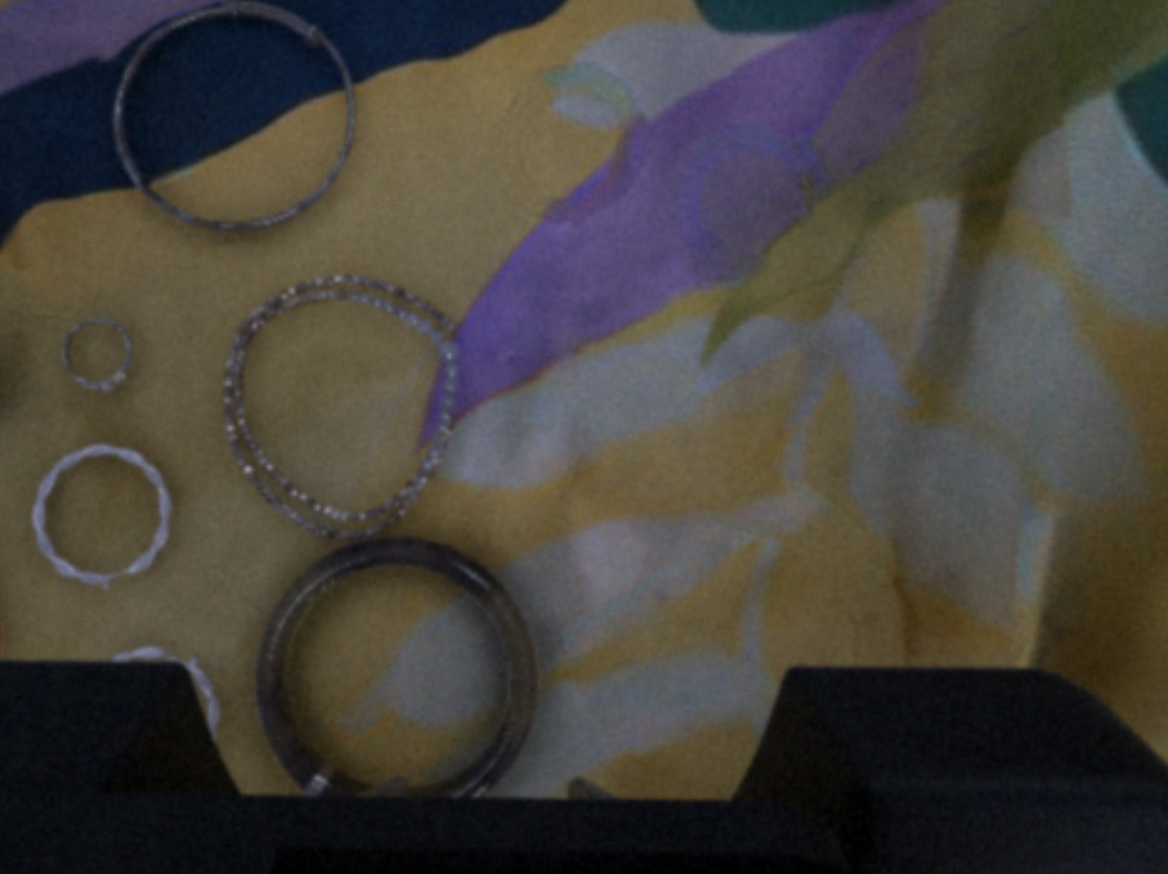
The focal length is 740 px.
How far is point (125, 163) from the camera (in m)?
0.21
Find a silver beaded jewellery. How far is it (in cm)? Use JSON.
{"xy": [427, 469], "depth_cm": 20.5}
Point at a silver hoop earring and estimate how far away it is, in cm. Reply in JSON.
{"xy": [93, 451], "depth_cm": 20.8}
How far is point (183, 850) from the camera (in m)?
0.04
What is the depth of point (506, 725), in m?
0.19
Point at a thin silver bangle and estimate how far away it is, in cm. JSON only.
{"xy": [155, 38], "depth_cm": 21.4}
